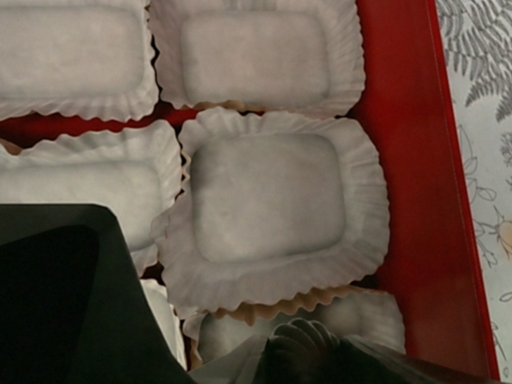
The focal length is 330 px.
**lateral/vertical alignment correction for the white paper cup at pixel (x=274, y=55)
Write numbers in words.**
left by one centimetre and up by eight centimetres

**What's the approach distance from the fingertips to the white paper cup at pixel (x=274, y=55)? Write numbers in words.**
seven centimetres

